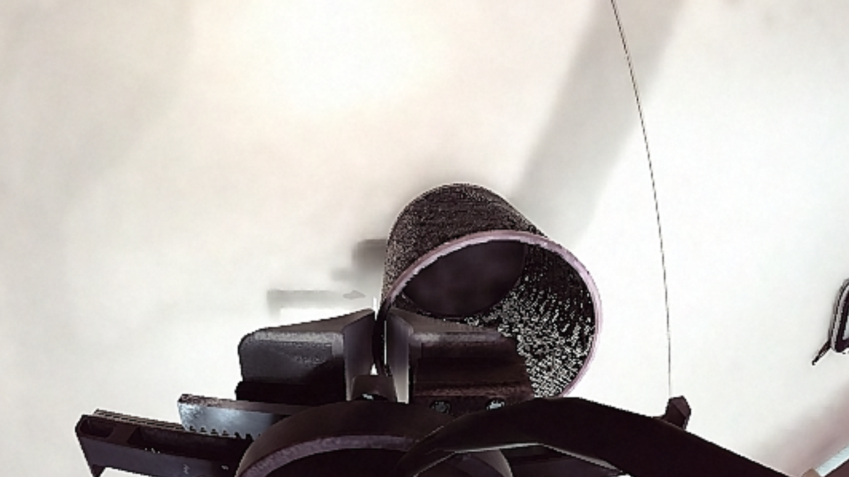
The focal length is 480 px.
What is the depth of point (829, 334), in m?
0.289
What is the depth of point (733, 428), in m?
0.307
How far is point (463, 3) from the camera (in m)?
0.238
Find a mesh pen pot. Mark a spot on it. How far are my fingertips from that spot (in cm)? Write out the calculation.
Where the fingertips would meet: at (381, 317), depth ≈ 19.6 cm
Mesh pen pot: at (471, 256), depth ≈ 26.6 cm
Ahead = object depth − fingertip depth = 26.6 − 19.6 = 7.0 cm
Right of the fingertips ≈ 4.9 cm
Down from the fingertips ≈ -1.6 cm
Straight-line distance = √(ahead² + right² + down²) = √(7.0² + 4.9² + (-1.6)²) = 8.7 cm
